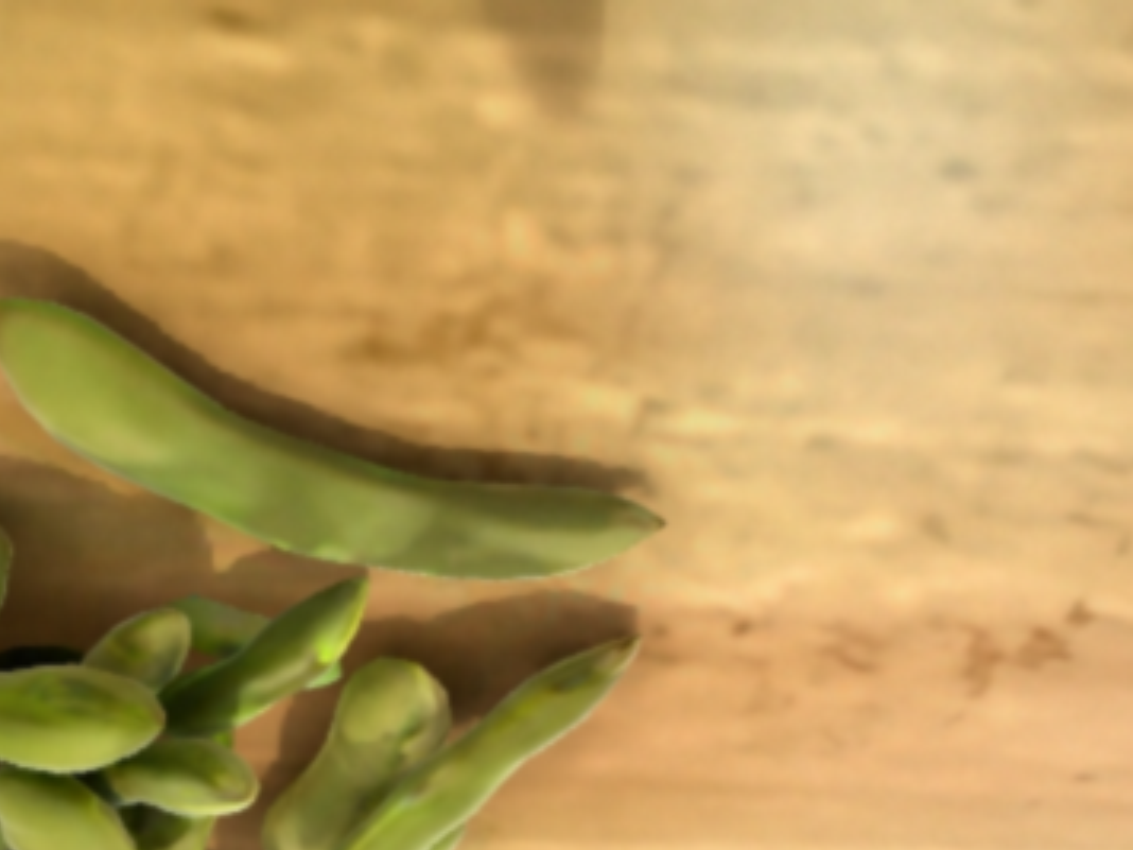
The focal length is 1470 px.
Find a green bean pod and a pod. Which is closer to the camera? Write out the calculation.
Green bean pod: pixel (154, 412), depth ≈ 14.3 cm
Pod: pixel (568, 698), depth ≈ 17.3 cm
Comparison: 14.3 < 17.3
Answer: green bean pod
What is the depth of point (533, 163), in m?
0.133
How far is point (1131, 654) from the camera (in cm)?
18.6
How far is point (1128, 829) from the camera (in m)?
0.216
